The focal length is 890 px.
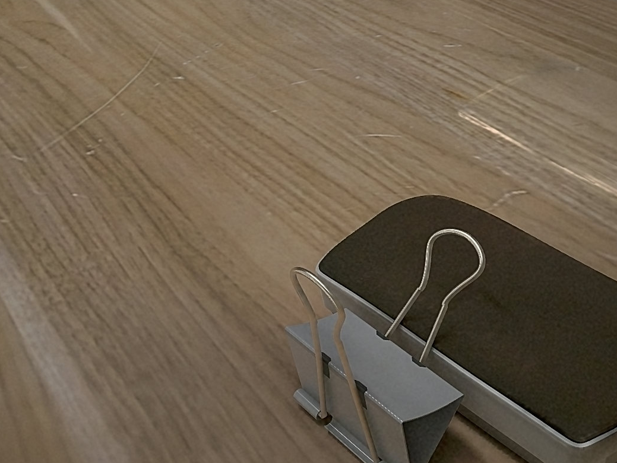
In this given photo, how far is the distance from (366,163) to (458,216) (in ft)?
0.29

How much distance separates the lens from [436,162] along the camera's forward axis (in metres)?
0.38

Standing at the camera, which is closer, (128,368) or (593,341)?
(593,341)

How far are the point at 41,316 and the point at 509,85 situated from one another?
238 millimetres

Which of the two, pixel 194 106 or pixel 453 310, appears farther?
pixel 194 106

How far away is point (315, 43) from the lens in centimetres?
48.3

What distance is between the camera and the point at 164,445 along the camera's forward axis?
0.28 meters

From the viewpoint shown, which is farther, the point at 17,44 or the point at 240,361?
the point at 17,44

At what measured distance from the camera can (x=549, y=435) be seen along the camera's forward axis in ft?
0.77

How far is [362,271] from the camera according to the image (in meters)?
0.29

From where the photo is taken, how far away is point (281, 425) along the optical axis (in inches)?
11.08

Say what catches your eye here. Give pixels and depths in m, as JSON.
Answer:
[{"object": "grey paper clamp", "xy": [332, 368], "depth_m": 0.253}]

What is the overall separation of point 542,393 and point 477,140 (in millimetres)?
171

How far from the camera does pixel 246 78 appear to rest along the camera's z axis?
0.46 metres

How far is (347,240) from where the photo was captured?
30.4 centimetres

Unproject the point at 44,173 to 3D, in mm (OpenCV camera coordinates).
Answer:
(-123, -27, 415)

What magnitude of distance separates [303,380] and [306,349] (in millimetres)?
23

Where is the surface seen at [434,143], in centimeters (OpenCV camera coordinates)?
(5.6, -3.9, 39.3)
